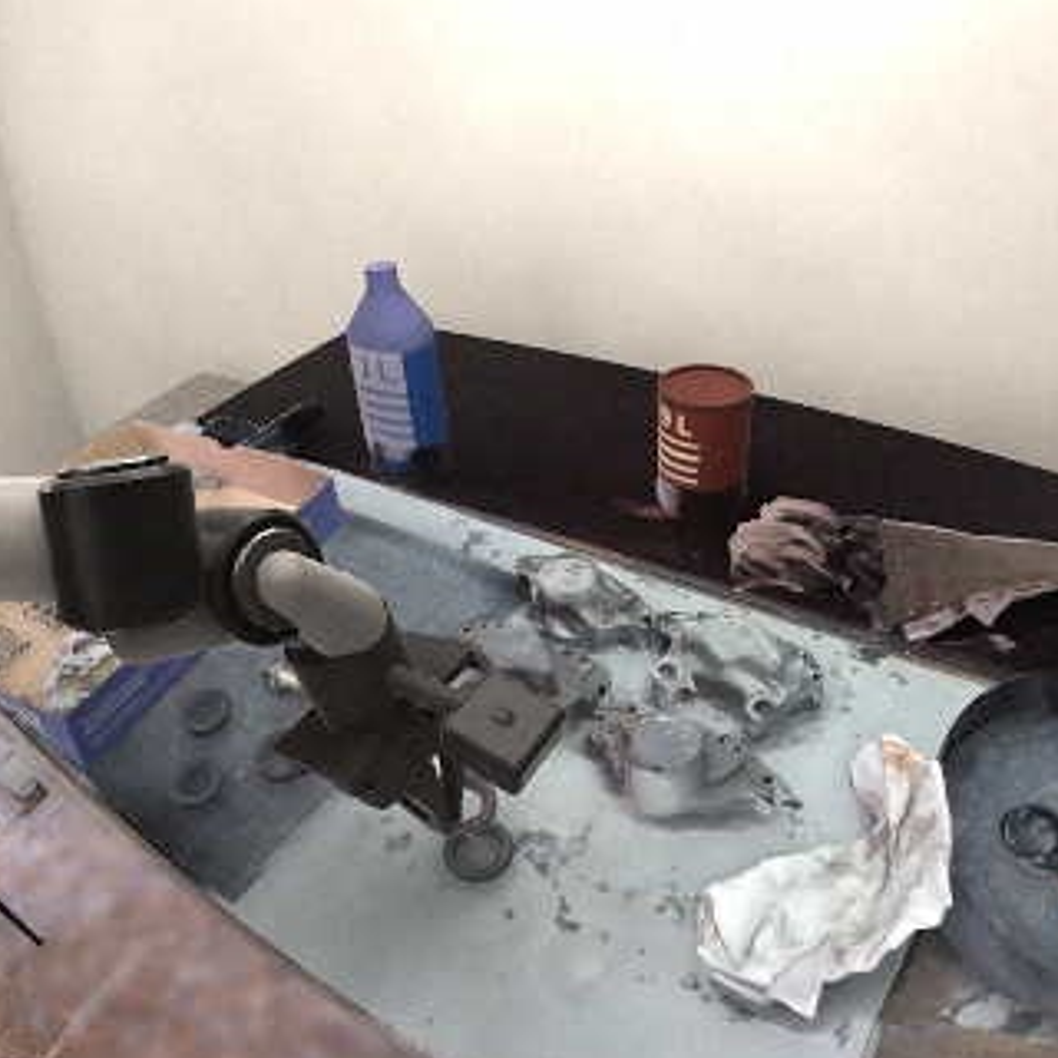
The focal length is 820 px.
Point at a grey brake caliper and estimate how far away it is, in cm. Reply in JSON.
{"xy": [692, 765], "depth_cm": 47.4}
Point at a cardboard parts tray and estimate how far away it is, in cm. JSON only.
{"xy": [94, 729], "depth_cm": 51.3}
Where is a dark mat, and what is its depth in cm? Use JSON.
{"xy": [196, 838], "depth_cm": 47.5}
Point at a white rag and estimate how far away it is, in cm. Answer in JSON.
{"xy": [861, 884], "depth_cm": 43.9}
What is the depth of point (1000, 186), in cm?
70.4
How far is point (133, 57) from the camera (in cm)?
114.2
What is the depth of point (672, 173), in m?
0.869
